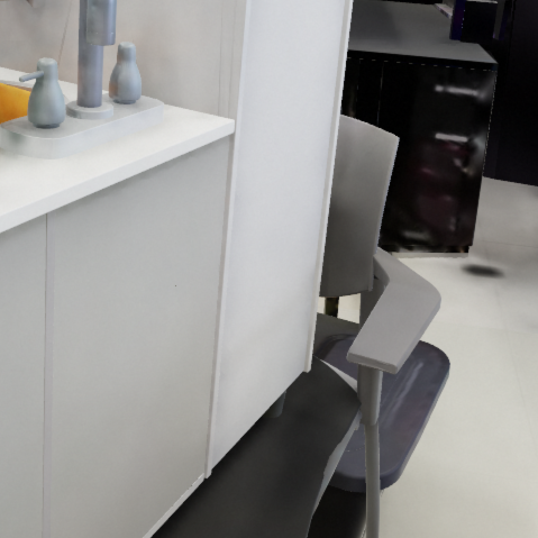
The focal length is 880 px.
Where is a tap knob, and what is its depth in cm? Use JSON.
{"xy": [42, 114], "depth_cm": 63.4}
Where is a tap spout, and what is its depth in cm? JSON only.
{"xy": [100, 5], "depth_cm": 57.9}
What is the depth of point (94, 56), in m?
0.671
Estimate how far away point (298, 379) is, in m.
1.155
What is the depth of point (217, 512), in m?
0.905
